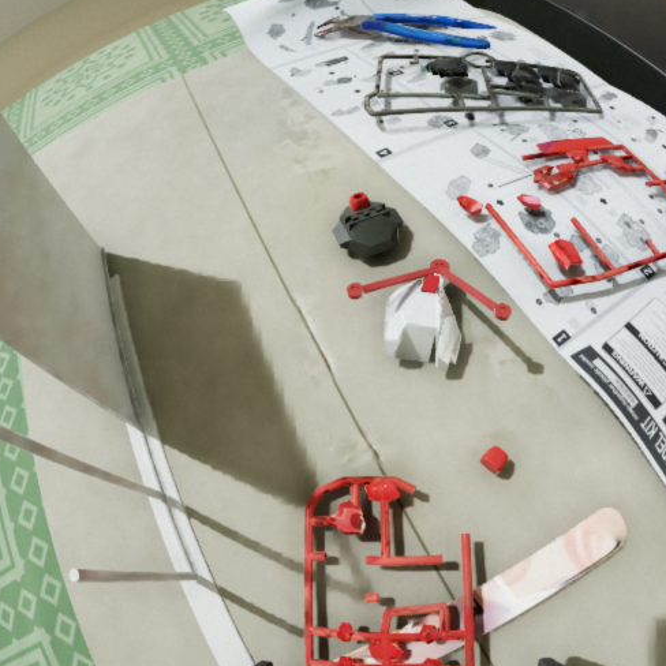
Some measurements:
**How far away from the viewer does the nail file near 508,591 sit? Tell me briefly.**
The nail file near 508,591 has a depth from the camera of 111 mm.

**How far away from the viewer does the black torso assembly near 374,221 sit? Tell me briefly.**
The black torso assembly near 374,221 has a depth from the camera of 170 mm.

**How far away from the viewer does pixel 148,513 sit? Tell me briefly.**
Pixel 148,513 has a depth from the camera of 140 mm.

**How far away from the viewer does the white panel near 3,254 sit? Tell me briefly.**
The white panel near 3,254 has a depth from the camera of 105 mm.

